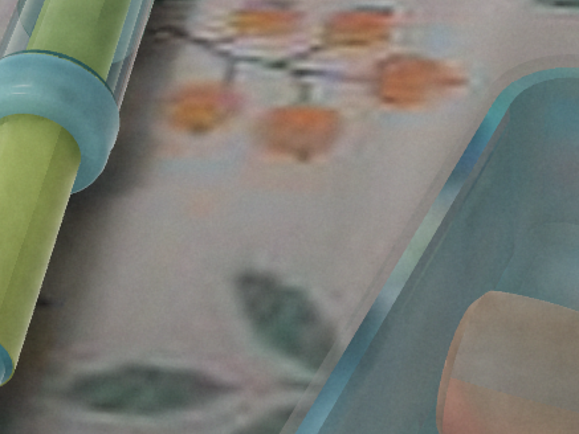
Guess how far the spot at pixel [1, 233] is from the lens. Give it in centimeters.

The spot at pixel [1, 233] sits 26.3 centimeters from the camera.

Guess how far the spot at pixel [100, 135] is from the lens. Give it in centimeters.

In camera coordinates, the spot at pixel [100, 135] has a depth of 28.9 centimeters.

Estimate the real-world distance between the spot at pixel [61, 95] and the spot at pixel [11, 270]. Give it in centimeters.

A string stretched from the spot at pixel [61, 95] to the spot at pixel [11, 270] would measure 4.3 centimeters.

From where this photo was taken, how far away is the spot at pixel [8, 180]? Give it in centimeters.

Seen from the camera, the spot at pixel [8, 180] lies at a depth of 27.2 centimeters.

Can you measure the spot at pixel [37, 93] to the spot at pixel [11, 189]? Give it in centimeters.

Going straight from the spot at pixel [37, 93] to the spot at pixel [11, 189] covers 2.3 centimeters.

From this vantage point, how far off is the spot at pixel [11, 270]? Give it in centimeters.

The distance from the camera to the spot at pixel [11, 270] is 25.9 centimeters.

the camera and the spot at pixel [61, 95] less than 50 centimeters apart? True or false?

True

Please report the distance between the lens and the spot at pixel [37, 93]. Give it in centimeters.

The spot at pixel [37, 93] sits 28.2 centimeters from the camera.

